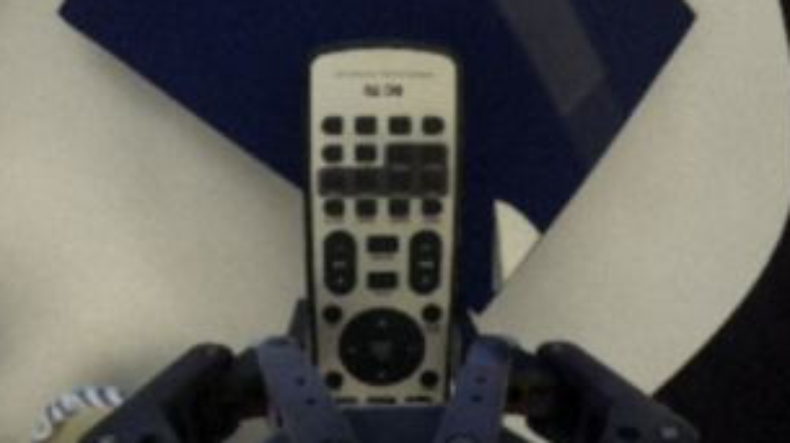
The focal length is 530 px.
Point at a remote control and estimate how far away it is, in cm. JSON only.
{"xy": [405, 182], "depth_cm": 16.4}
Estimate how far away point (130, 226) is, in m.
0.28
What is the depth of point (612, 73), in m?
0.21
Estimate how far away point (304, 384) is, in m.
0.12
